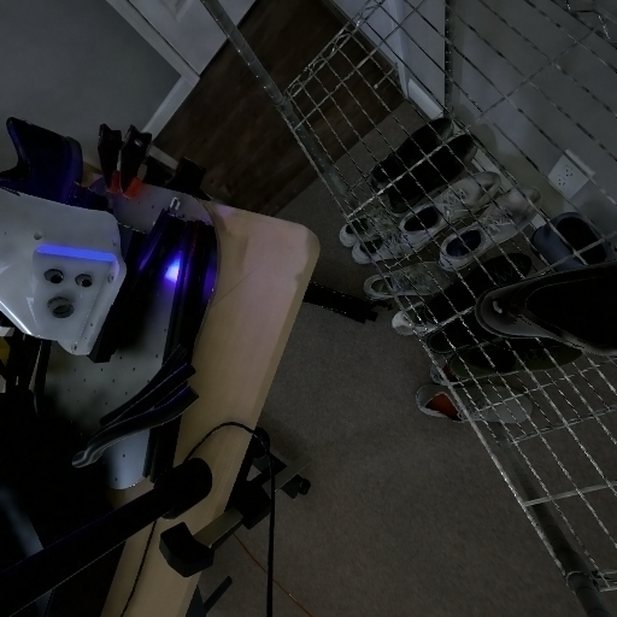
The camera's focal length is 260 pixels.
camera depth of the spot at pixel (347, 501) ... 100 cm.
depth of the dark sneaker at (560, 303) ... 30 cm.
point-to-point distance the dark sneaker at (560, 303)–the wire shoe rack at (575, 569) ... 31 cm.
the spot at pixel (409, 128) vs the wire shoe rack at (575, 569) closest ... The wire shoe rack at (575, 569).
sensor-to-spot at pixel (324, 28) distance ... 123 cm.
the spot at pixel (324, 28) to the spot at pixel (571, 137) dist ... 128 cm.
